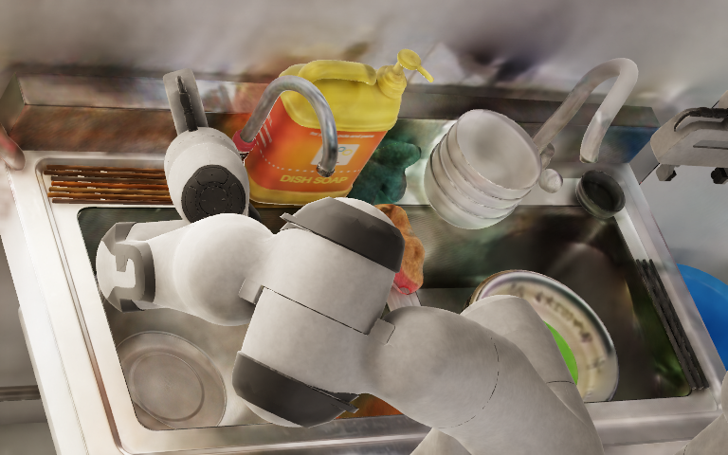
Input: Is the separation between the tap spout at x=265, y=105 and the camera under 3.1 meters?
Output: yep
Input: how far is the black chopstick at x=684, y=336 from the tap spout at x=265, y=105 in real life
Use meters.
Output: 0.73 meters
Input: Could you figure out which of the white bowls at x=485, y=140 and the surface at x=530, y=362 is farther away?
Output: the white bowls at x=485, y=140
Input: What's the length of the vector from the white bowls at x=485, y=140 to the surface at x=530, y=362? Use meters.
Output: 0.77 meters
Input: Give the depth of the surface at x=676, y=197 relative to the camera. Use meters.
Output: 3.14 meters
